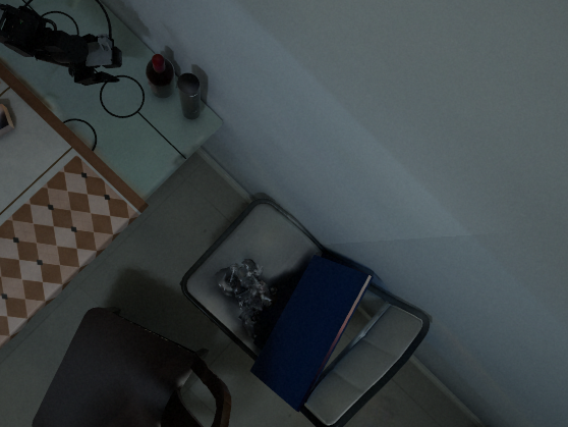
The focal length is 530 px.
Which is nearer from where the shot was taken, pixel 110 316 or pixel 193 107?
pixel 193 107

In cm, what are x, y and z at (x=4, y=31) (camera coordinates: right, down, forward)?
(-56.0, -36.5, 105.3)

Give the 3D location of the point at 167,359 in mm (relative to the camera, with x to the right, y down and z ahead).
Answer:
(-386, 481, 1757)

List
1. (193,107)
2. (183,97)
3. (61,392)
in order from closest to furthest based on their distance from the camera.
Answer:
1. (183,97)
2. (193,107)
3. (61,392)

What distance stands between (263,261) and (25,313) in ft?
2.43

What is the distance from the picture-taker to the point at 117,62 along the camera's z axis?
117.1 cm

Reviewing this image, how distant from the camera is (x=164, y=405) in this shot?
5.685ft

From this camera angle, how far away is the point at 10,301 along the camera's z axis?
4.516 feet

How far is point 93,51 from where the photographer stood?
1174 mm

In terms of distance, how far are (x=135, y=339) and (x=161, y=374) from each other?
141mm

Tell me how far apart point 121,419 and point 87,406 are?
118 mm

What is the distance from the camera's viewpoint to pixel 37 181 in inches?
55.44

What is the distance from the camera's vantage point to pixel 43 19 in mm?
1106

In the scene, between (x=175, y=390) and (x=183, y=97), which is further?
(x=175, y=390)

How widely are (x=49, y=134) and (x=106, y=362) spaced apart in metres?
0.76

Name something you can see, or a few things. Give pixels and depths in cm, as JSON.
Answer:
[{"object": "dark bottle", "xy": [157, 82], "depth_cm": 135.6}, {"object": "dark cylinder", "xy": [185, 96], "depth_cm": 126.1}]

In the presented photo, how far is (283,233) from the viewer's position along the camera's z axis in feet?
5.96

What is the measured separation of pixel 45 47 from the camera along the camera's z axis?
42.61 inches
